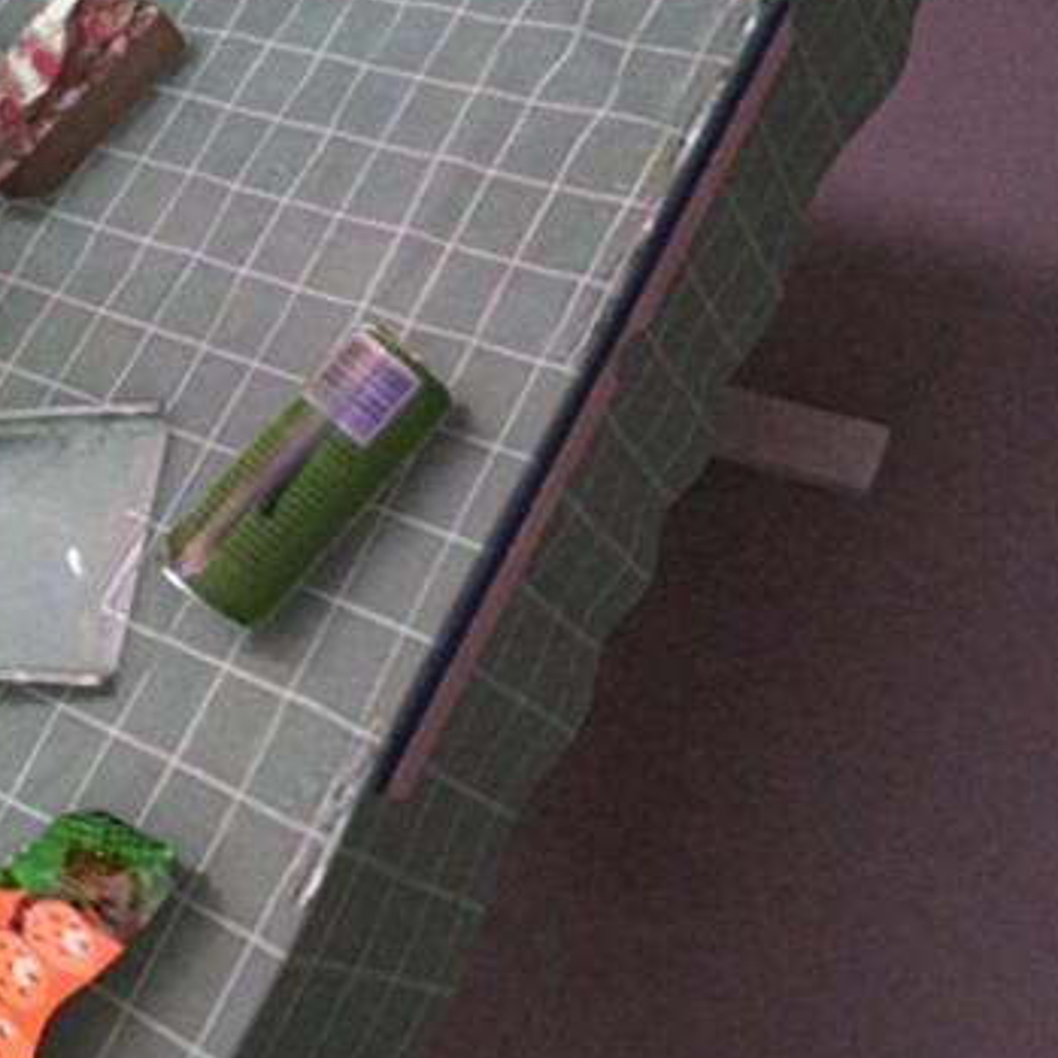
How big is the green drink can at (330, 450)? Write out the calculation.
Physical size: about 14.5 cm
Endpoints: (194, 601), (417, 355)
Size in the image = sqrt((417 - 194)^2 + (601 - 355)^2) = 332 px
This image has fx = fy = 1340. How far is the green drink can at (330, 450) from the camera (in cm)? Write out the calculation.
Distance = focal length * physical size / size in the image = 1340 * 14.5 / 332 = 58.5 cm
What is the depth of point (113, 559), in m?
0.664
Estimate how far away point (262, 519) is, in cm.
58.6
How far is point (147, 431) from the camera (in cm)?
69.3
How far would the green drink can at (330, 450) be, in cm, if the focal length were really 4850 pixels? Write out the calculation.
Distance = focal length * physical size / size in the image = 4850 * 14.5 / 332 = 211.8 cm
